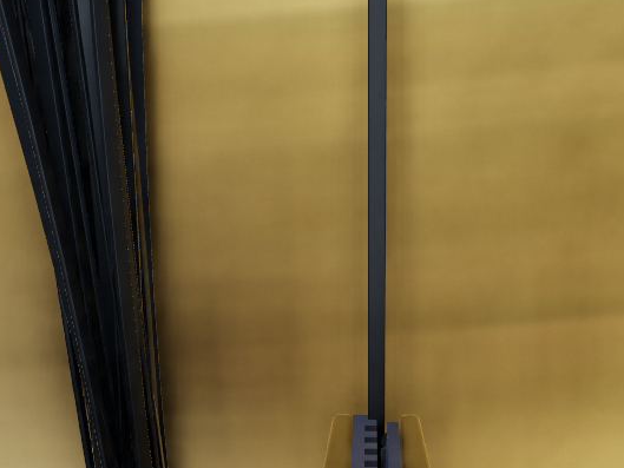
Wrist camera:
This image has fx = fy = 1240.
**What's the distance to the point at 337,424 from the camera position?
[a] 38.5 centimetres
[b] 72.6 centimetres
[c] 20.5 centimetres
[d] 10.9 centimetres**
c

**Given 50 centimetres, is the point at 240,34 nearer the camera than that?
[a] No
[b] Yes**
b

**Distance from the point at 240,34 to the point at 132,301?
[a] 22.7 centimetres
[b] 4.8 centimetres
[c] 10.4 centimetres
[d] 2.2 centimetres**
b

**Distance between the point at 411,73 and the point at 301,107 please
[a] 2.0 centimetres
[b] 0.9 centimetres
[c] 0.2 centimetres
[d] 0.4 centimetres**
a

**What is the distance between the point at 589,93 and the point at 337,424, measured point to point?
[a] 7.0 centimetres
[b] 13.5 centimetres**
a

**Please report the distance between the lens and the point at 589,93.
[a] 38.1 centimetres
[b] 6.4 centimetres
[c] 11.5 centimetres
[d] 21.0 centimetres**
d

